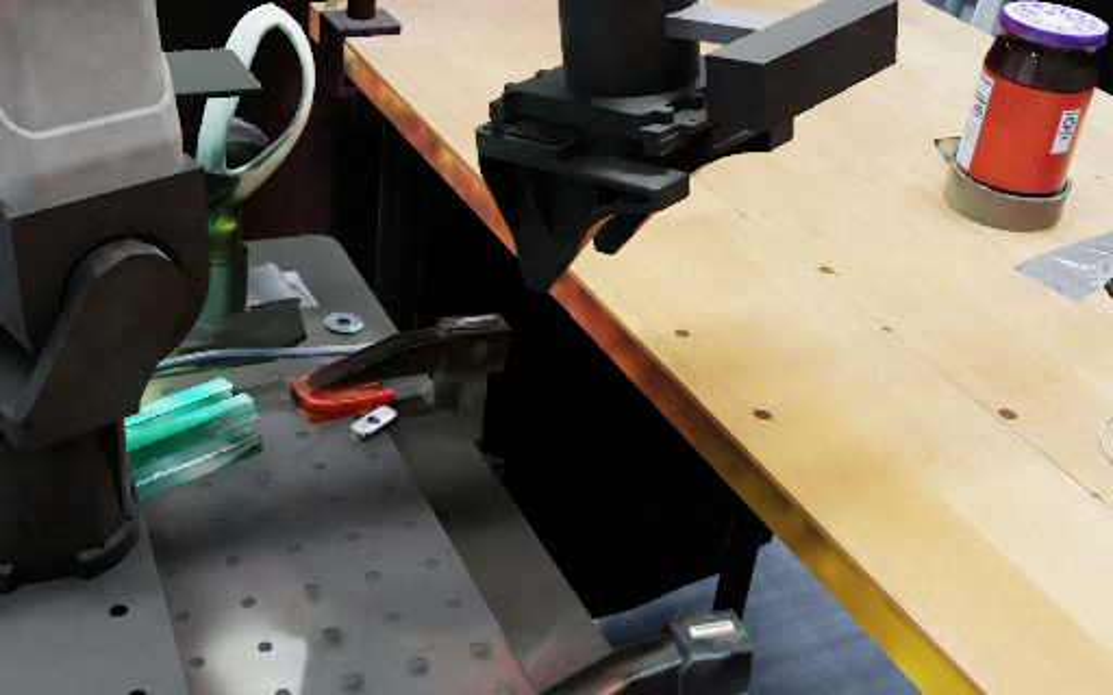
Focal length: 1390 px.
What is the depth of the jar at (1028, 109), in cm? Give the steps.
Real size ~ 9.8 cm
Endpoints: (1004, 195), (1047, 46)
Size in pixels = sqrt((1047 - 1004)**2 + (195 - 46)**2) = 155 px
Distance = focal length * real size / size in pixels = 1390 * 9.8 / 155 = 87.9 cm
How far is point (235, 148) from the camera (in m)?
0.71
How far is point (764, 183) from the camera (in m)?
0.93
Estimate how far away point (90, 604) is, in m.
0.46
